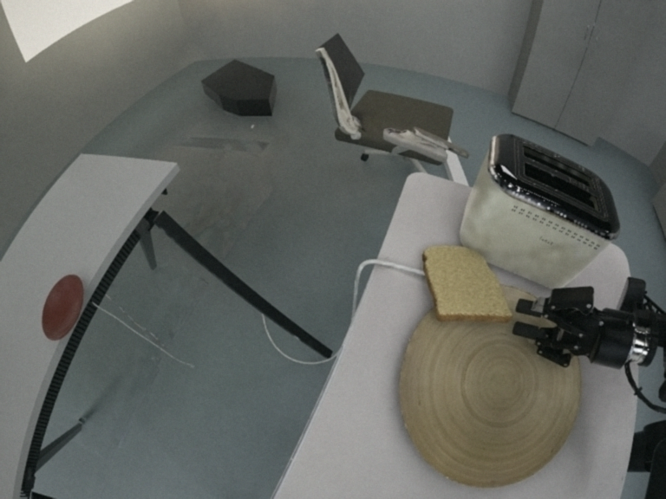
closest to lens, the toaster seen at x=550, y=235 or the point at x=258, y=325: toaster seen at x=550, y=235
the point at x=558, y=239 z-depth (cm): 32.7
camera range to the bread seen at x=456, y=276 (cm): 40.0
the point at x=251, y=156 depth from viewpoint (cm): 180.2
